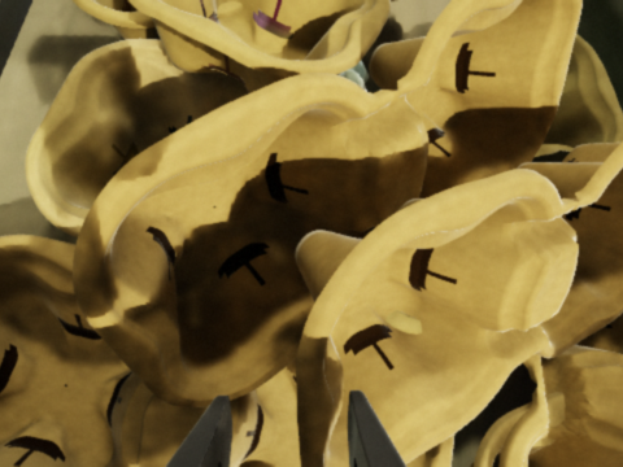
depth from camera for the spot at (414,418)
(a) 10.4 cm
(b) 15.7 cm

(b)

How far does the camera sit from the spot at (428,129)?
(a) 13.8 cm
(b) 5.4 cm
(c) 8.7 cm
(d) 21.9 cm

(d)

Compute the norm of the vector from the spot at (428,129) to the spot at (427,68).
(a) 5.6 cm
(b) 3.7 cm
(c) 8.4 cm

(c)

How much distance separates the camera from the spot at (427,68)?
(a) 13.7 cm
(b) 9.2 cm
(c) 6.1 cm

(a)

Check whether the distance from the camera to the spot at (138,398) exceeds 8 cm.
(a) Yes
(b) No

(a)

